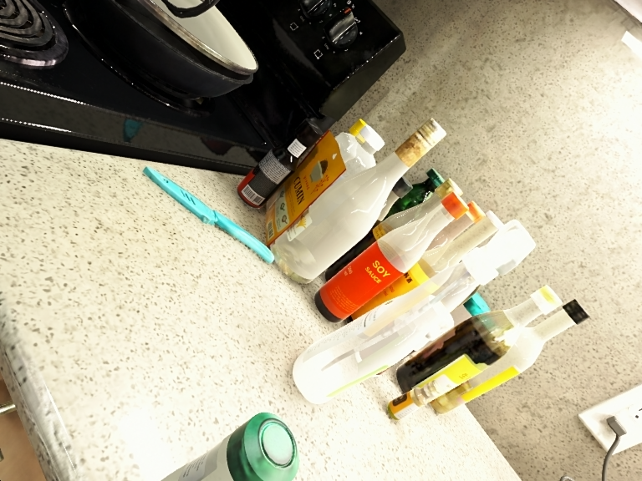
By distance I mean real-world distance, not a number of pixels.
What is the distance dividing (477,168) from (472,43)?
21.5 centimetres

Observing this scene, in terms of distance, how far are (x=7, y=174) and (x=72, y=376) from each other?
197 mm

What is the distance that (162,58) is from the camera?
1.648 ft

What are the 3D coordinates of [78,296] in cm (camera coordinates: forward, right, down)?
(32.7, -19.7, 4.5)

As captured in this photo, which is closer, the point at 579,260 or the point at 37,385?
the point at 37,385

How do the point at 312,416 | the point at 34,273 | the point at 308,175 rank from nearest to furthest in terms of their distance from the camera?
1. the point at 34,273
2. the point at 312,416
3. the point at 308,175

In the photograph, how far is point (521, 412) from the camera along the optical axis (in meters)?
0.69

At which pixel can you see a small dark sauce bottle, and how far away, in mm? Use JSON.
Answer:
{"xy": [287, 157], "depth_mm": 598}

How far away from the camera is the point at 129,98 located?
49.1 cm

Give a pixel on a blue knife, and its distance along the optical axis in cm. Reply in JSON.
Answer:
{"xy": [183, 194], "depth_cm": 51.5}

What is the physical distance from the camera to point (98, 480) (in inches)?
10.01

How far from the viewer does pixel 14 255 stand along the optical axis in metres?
0.31

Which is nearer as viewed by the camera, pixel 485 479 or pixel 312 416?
pixel 312 416

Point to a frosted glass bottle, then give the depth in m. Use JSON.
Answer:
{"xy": [349, 200], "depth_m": 0.527}

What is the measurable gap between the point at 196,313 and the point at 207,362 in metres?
0.06

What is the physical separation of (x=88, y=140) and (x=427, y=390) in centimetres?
50.2

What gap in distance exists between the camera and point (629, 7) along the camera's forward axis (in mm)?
598

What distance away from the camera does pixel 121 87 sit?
1.629 ft

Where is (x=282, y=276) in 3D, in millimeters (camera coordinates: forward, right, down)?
(572, -54, 52)

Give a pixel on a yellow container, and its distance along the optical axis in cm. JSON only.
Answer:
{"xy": [301, 182], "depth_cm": 61.3}

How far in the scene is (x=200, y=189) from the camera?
56.7cm

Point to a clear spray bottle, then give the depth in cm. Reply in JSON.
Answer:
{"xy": [324, 361], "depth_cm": 41.4}
